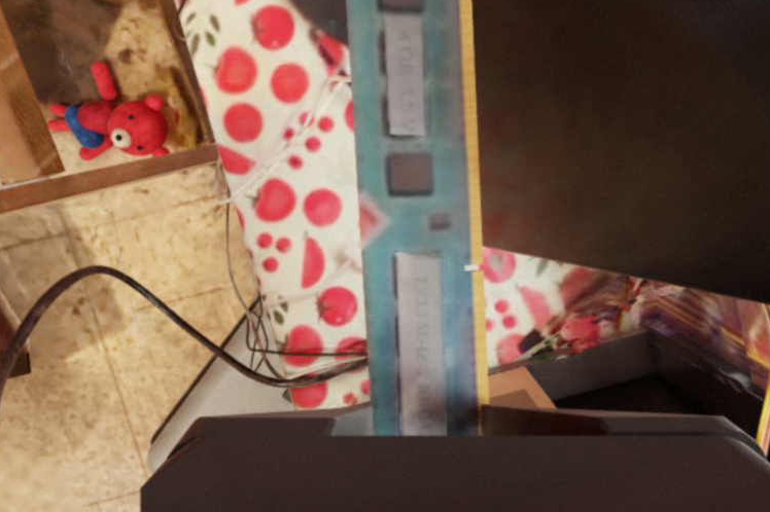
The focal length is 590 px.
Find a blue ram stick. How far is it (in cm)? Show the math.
Pixel: (391, 62)
Edge pixels: (357, 183), (479, 178)
Size in the image = √((479 − 357)² + (183 − 178)²) = 122 px
Actual size ≈ 2.9 cm
Distance from the camera = focal length × actual size ÷ size in the image = 590 × 2.9 ÷ 122 = 14.0 cm
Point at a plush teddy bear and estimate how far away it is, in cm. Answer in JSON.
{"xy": [142, 117], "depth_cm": 112.2}
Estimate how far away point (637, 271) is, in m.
0.175
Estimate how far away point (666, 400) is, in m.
0.490
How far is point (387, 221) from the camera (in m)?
0.137
